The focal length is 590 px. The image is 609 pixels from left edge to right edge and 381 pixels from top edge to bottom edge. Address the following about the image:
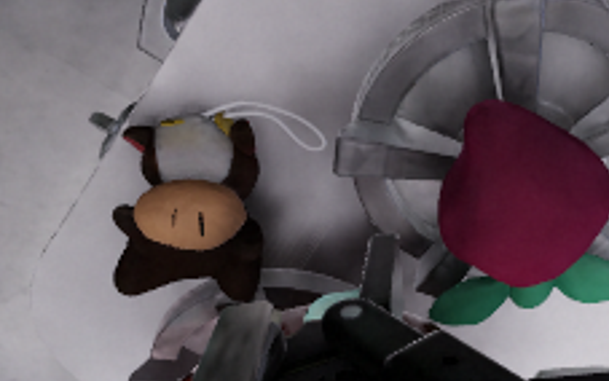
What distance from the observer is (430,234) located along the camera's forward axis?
0.25 meters

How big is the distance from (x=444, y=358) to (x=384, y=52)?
0.14 m

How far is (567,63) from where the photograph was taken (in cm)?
20.1

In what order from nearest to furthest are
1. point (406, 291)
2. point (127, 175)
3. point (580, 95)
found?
point (580, 95) < point (127, 175) < point (406, 291)

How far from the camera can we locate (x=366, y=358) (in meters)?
0.10

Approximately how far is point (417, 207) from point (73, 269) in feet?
0.52

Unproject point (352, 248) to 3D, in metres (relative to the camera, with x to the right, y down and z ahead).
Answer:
(0.024, 0.027, 0.272)

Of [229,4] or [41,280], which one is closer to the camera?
[229,4]

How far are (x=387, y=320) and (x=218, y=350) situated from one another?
0.100ft

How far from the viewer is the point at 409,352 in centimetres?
9.3

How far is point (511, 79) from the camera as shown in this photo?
0.618 feet

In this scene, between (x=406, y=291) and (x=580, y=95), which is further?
(x=406, y=291)

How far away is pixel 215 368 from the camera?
10.0 centimetres

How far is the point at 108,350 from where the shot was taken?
0.33m

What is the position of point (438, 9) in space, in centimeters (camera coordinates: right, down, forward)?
(4.7, -6.2, 19.9)

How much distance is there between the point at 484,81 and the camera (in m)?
0.21

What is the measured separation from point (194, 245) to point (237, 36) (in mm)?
76
